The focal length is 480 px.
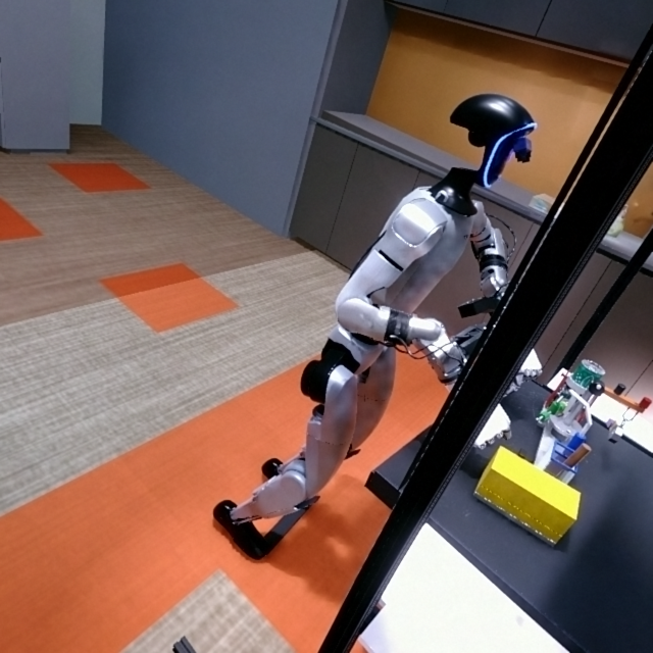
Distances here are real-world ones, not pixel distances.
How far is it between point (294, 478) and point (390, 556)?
668mm

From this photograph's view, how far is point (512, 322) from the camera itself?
0.402 metres

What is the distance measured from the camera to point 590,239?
1.126 ft

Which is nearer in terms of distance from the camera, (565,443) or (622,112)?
(622,112)

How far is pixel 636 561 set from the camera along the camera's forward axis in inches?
33.32

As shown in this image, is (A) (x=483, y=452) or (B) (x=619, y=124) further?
(A) (x=483, y=452)

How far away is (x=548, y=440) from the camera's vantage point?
1.055m

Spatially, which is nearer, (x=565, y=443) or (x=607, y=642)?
(x=607, y=642)

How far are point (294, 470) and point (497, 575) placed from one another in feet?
1.920

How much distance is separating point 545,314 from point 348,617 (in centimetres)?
49.6

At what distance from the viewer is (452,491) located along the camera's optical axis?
0.866 m

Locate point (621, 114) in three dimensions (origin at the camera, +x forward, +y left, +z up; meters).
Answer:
(0.315, -0.193, 0.139)

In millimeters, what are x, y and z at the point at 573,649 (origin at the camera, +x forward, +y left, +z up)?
(679, -349, -455)

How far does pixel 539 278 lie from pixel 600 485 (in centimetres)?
82.0

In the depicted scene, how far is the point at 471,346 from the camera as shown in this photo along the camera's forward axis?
858mm

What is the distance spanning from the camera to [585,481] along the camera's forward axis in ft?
3.258

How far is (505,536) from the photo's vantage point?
813 mm

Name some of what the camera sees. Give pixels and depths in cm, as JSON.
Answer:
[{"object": "green can", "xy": [587, 370], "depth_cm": 107.8}]
